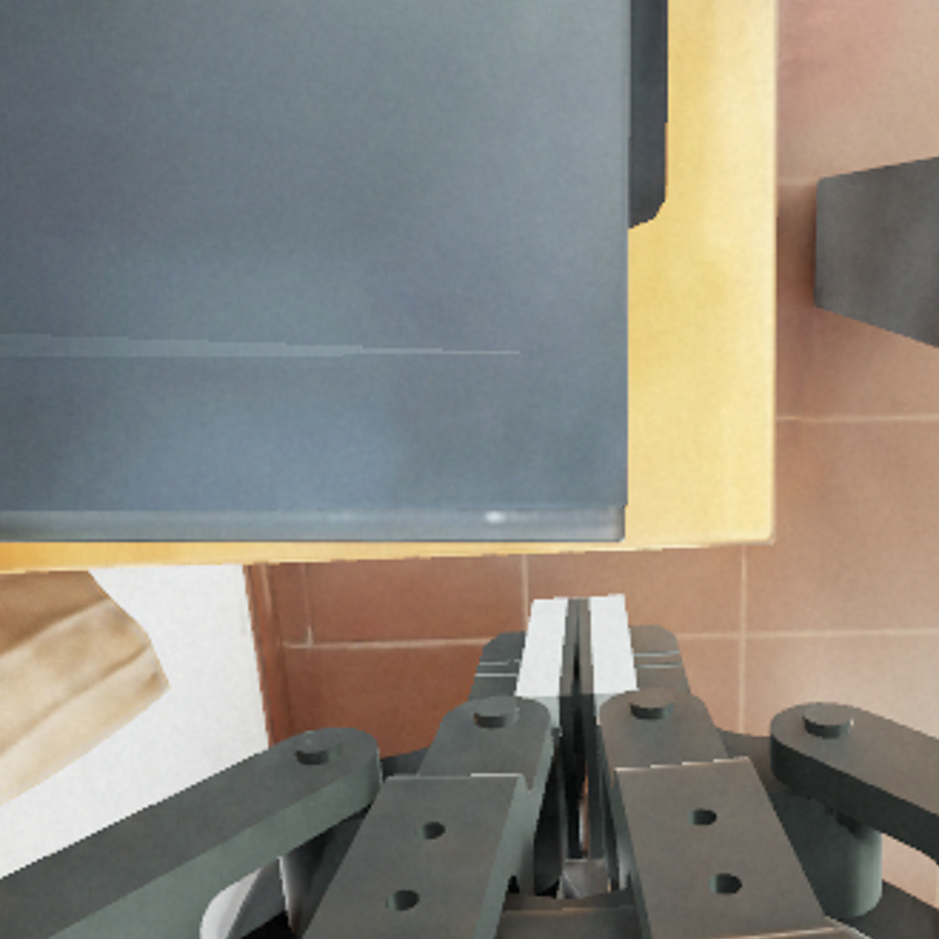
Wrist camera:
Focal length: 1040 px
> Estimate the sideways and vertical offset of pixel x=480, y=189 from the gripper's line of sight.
Left by 1.0 inches, up by 2.9 inches.
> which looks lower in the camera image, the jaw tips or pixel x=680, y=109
The jaw tips.
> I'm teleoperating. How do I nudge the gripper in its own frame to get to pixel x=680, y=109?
Right by 1.6 inches, up by 4.4 inches, forward by 12.6 inches.
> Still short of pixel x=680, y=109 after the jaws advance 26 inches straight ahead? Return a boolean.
False
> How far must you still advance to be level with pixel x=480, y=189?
5.2 inches.
